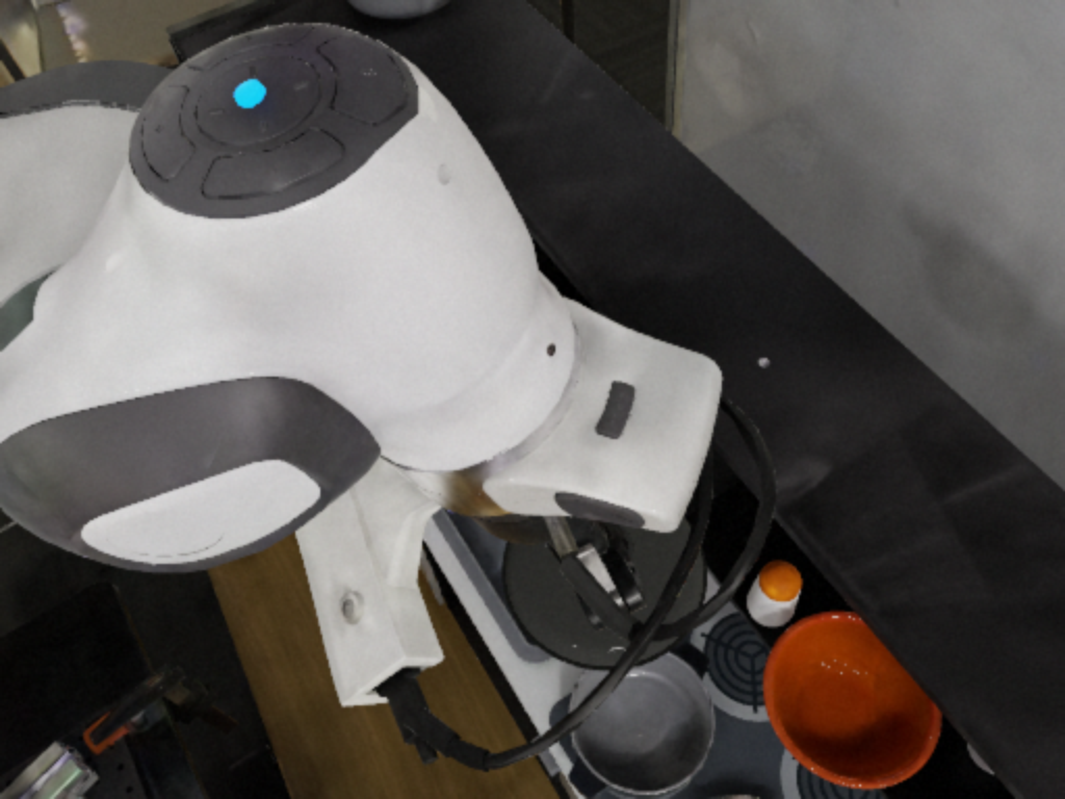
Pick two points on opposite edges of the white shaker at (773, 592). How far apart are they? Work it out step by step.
True size ≈ 3.2 cm
Edge pixels: (753, 582), (796, 604)
Size in the image = sqrt((796 - 753)^2 + (604 - 582)^2) = 48 px
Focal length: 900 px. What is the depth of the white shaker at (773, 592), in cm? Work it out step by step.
Distance from the camera = focal length * true size / size in the image = 900 * 3.2 / 48 = 60.0 cm
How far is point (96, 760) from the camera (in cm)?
90.3
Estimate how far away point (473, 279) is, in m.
0.241
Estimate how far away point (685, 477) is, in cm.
30.7
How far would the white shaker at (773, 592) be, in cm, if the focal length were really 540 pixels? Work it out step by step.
Distance from the camera = focal length * true size / size in the image = 540 * 3.2 / 48 = 36.0 cm
